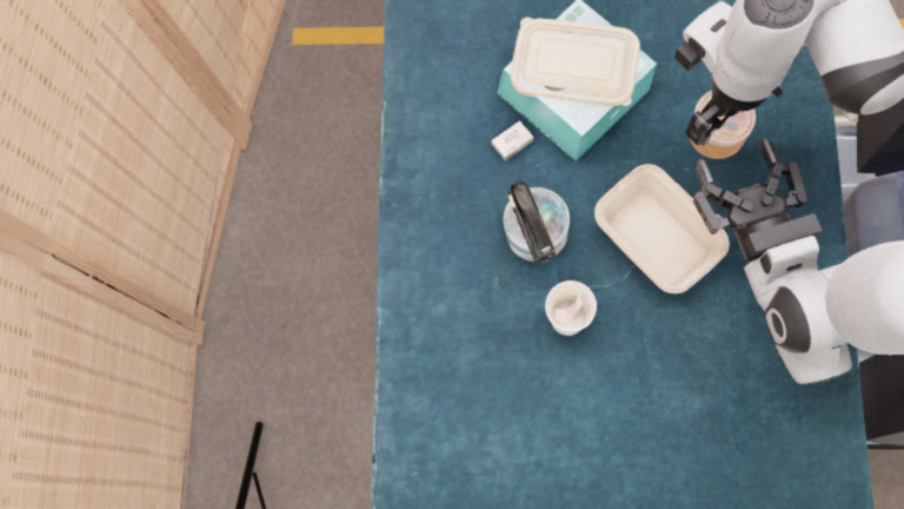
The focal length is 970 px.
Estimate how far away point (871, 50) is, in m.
1.03
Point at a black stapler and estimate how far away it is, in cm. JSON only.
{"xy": [546, 250], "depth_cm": 137.7}
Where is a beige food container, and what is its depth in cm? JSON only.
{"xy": [631, 211], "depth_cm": 149.4}
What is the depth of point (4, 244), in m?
1.43
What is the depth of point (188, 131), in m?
2.05
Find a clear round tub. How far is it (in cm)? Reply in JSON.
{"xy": [715, 153], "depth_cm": 137.3}
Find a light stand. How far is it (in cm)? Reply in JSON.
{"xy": [244, 481], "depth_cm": 195.7}
